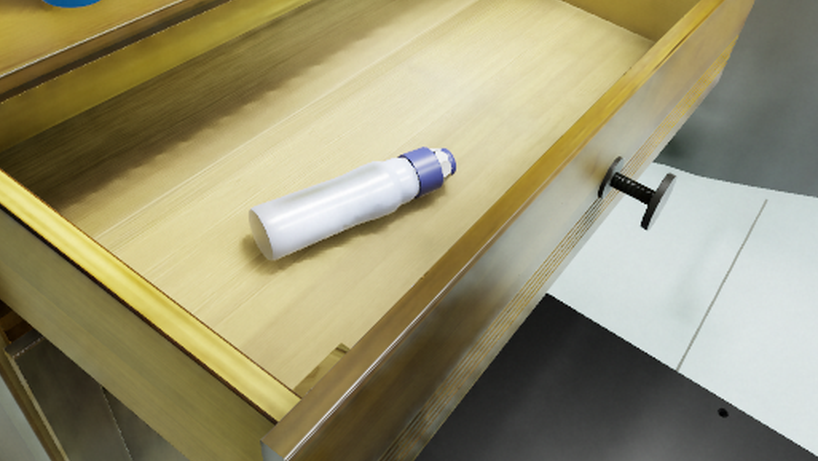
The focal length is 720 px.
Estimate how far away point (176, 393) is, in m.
0.305
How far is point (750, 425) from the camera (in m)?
0.673
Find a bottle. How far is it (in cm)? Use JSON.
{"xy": [329, 211], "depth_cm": 43.2}
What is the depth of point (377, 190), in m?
0.447
